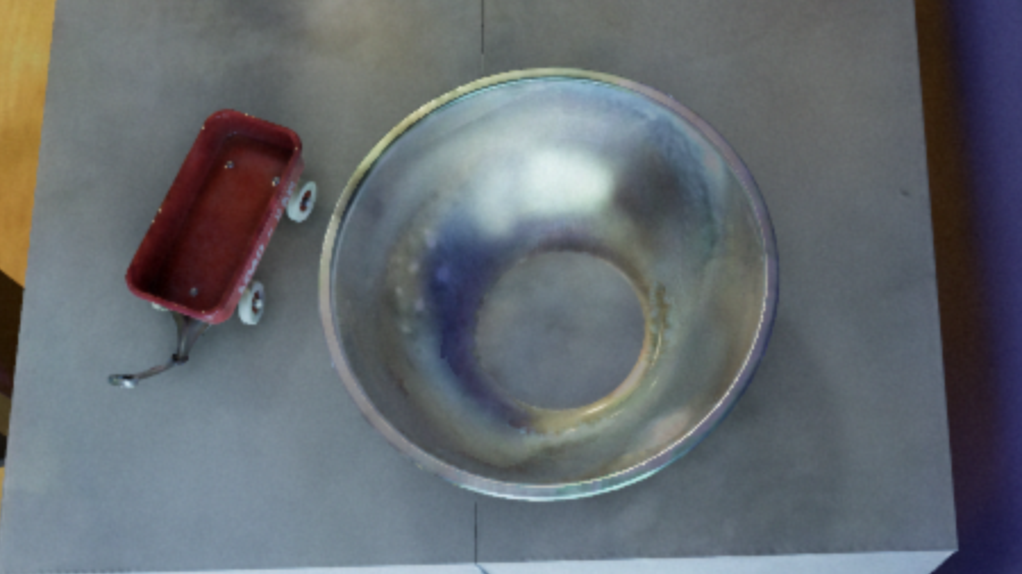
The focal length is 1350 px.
Q1. How far away does the silver metal bowl sit from the point where this was shot (cm)? Digits only.
A1. 65.5

Q2. If I'm looking through this camera, how far away is the red cart (cm)? Digits only.
A2. 64.2

Q3. Would you mind estimating how wide the silver metal bowl is (cm)? Digits only.
A3. 19.6

